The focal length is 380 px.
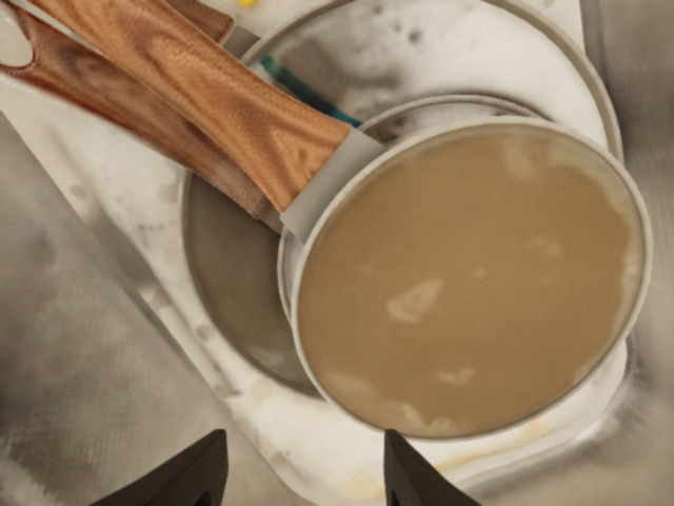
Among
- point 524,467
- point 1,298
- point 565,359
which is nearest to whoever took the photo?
point 1,298

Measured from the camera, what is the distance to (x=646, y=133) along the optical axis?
211 millimetres

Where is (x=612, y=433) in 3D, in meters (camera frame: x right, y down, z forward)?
(0.237, 0.155, 0.324)

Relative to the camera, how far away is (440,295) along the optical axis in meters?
0.178

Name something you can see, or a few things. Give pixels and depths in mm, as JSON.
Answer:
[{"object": "saucepan", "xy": [513, 293], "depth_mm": 182}]

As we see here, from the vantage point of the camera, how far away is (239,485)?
11.13 inches

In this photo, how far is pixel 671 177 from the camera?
0.209 meters

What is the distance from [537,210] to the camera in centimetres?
16.6

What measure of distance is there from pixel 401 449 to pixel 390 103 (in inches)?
6.46

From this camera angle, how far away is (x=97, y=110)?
16.3 cm

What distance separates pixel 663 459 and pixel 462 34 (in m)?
0.340

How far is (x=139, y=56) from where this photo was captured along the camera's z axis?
123 millimetres

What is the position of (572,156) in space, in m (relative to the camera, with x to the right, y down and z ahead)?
(0.099, -0.040, 0.158)

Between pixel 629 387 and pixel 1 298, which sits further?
pixel 629 387

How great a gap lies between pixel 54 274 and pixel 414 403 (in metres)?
0.205

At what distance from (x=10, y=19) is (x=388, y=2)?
157 millimetres

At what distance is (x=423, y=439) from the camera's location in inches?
8.31

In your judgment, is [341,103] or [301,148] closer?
[301,148]
